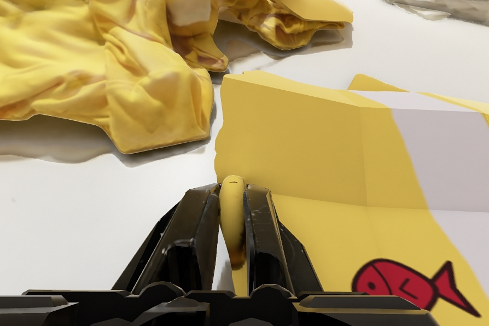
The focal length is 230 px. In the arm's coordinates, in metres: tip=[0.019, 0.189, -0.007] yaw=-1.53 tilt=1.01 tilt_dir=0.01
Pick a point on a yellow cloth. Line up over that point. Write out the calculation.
Yellow cloth: pixel (284, 23)
Going straight down, the gripper lands at: (232, 220)
Offset right in the picture ≈ 0.048 m
Offset up in the picture ≈ 0.210 m
Picture right, in the arm's axes = (cos(yaw), sin(yaw)) = (cos(-1.53), sin(-1.53)) = (0.041, -0.999)
Picture up, in the arm's axes = (-sin(yaw), cos(yaw)) = (0.999, 0.041)
Move = offset right × picture right + offset up × picture up = 0.048 × (0.041, -0.999) + 0.210 × (0.999, 0.041) = (0.212, -0.039) m
Goal = tip + move = (0.019, 0.189) + (0.212, -0.039) = (0.231, 0.150) m
Distance to move = √(0.212² + (-0.039)²) = 0.216 m
Lined up already (within 0.02 m)? 0.216 ≥ 0.02, so no
